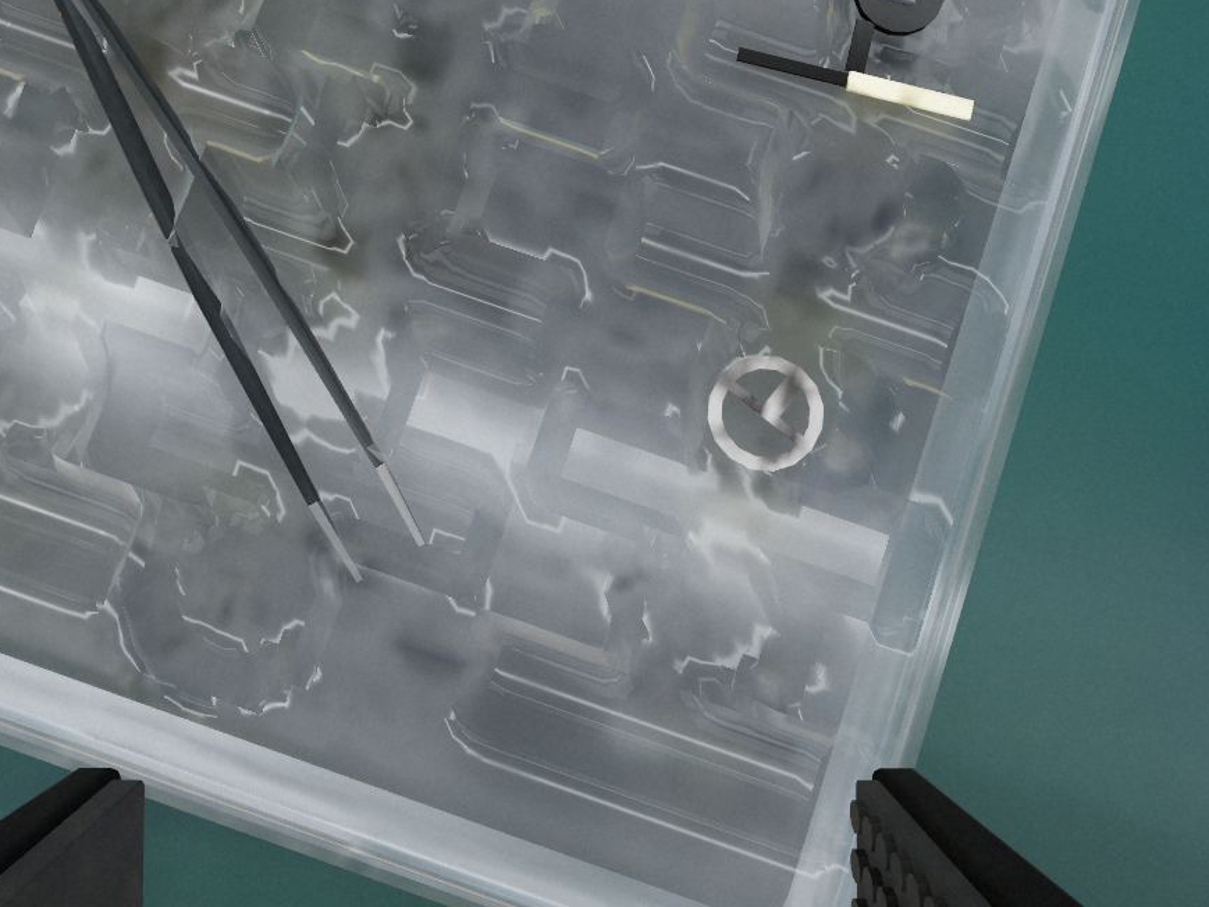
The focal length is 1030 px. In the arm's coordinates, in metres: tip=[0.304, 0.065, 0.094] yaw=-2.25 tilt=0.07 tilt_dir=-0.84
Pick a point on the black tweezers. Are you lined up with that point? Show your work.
Black tweezers: pixel (109, 95)
Spot straight below the gripper: (506, 773)
Gap right in the image ~ -0.057 m
Gap up in the image ~ 0.094 m
Image right, in the arm's axes = (cos(yaw), sin(yaw)) = (cos(-2.25), sin(-2.25)) = (-0.628, -0.778)
Image up, in the arm's axes = (-sin(yaw), cos(yaw)) = (0.778, -0.628)
Move = gap right * image right + gap up * image up = -0.057 * (-0.628, -0.778) + 0.094 * (0.778, -0.628) = (0.109, -0.015) m
Target = tip + move = (0.304, 0.065) + (0.109, -0.015) = (0.413, 0.050) m
Distance to move = sqrt(0.109**2 + (-0.015)**2) = 0.110 m
Lined up (within 0.02 m)? 0.110 >= 0.02, so no
